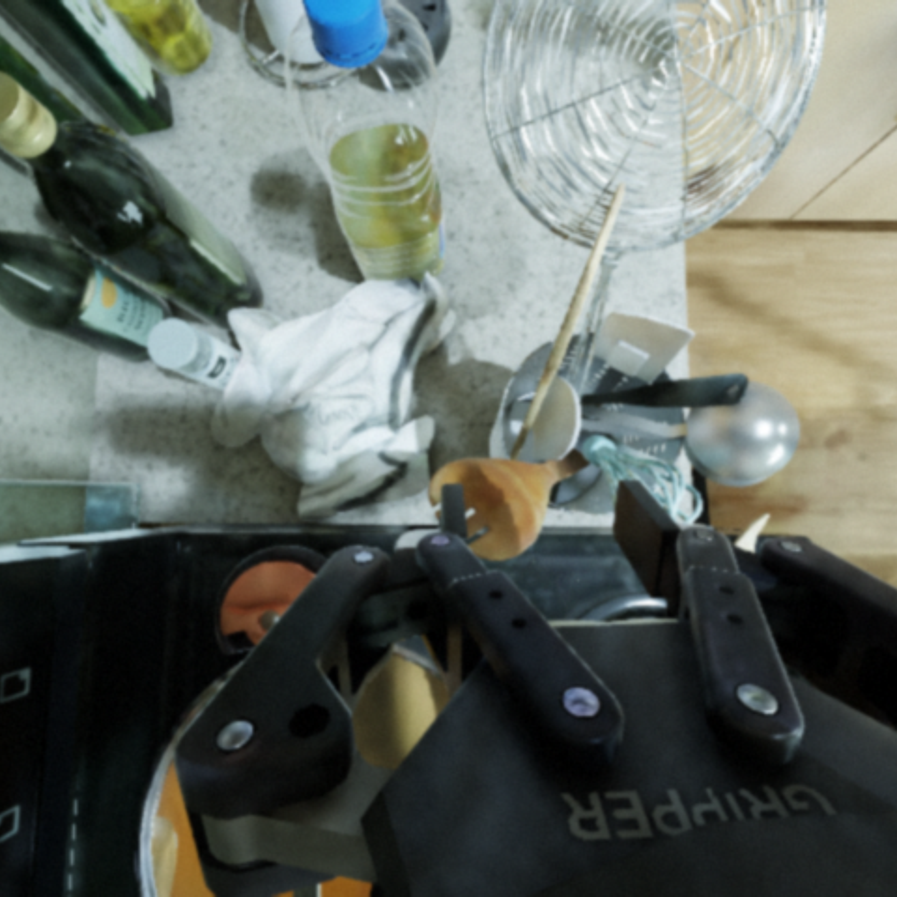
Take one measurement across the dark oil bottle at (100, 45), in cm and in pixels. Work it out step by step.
Actual span ≈ 6.7 cm
Edges: (69, 76), (121, 26)
Span in the image = √((121 − 69)² + (76 − 26)²) = 72 px
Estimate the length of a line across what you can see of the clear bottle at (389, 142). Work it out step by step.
Actual span ≈ 7.8 cm
Edges: (310, 154), (437, 135)
Span in the image = √((437 − 310)² + (154 − 135)²) = 128 px
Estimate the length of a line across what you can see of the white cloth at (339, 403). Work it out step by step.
Actual span ≈ 18.5 cm
Edges: (320, 312), (361, 506)
Span in the image = √((361 − 320)² + (506 − 312)²) = 198 px
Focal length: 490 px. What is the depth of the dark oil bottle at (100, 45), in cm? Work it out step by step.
Distance = focal length × actual span ÷ span in the image = 490 × 6.7 ÷ 72 = 45.6 cm
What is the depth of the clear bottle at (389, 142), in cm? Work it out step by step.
Distance = focal length × actual span ÷ span in the image = 490 × 7.8 ÷ 128 = 29.9 cm
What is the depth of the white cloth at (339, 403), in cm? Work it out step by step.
Distance = focal length × actual span ÷ span in the image = 490 × 18.5 ÷ 198 = 45.8 cm
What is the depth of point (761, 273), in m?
1.41
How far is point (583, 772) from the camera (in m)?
0.07
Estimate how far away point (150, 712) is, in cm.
40.9
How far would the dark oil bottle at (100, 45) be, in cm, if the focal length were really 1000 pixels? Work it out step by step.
Distance = focal length × actual span ÷ span in the image = 1000 × 6.7 ÷ 72 = 93.1 cm
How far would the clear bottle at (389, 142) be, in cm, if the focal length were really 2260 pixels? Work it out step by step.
Distance = focal length × actual span ÷ span in the image = 2260 × 7.8 ÷ 128 = 137.7 cm
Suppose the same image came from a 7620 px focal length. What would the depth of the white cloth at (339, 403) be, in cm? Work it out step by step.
Distance = focal length × actual span ÷ span in the image = 7620 × 18.5 ÷ 198 = 712.0 cm
